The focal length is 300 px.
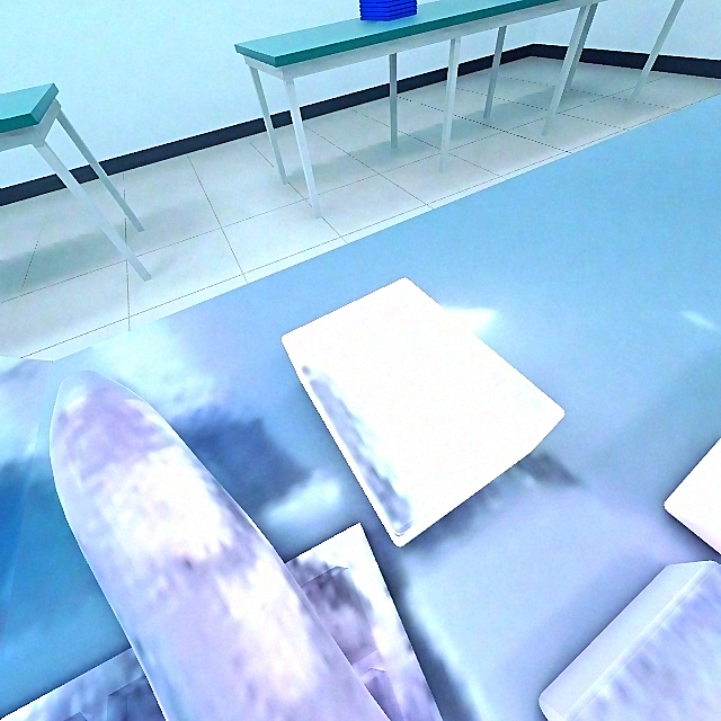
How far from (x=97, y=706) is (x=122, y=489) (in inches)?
3.96

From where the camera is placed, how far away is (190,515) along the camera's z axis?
0.564ft

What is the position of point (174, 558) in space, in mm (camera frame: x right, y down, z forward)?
(-96, 102, 157)

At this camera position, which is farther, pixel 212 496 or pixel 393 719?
pixel 212 496

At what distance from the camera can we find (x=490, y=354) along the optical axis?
0.20 meters

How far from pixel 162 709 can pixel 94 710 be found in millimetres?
50

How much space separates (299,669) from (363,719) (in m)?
0.03

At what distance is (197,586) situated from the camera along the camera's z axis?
5.86 inches

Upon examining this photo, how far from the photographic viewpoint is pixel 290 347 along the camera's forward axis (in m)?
0.22

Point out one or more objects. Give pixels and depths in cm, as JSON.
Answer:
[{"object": "white box", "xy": [437, 432], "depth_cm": 17.0}]

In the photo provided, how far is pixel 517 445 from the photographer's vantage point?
6.35 inches

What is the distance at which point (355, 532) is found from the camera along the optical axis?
185 millimetres

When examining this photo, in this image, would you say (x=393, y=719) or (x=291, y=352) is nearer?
(x=393, y=719)

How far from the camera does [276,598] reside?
0.15m

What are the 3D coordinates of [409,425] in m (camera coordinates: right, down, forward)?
(0.028, 0.037, 0.174)

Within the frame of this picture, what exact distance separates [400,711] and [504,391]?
0.534 ft

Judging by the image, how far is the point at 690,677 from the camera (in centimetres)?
12.3

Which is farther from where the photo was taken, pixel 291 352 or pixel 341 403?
pixel 291 352
